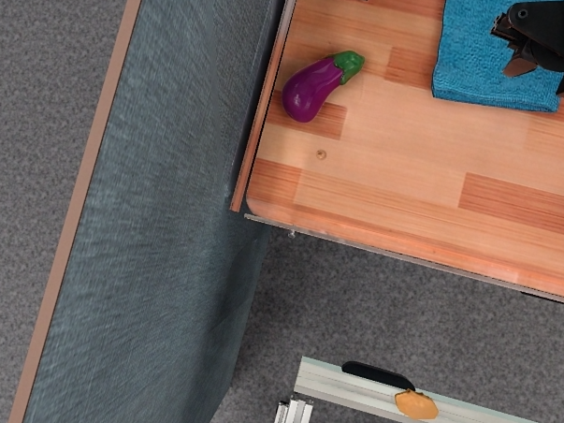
Is the surface at (389,303) less than 200 cm out from the lens?
=> yes
depth of the purple eggplant at pixel (313,92)
I need it in cm.
=> 40.5
In this image, which is closer: the surface at (561,133) or the surface at (244,231)?
=> surface at (561,133)
I'm trying to figure out if the surface at (114,18) or the surface at (432,33) is closer to the camera. Which?
=> surface at (432,33)
The surface at (561,133) to the purple eggplant at pixel (313,92), how far in cm?
=> 20.9
Tell me which of the surface at (214,411) and the surface at (53,222) is more distant from the lens.
=> surface at (53,222)
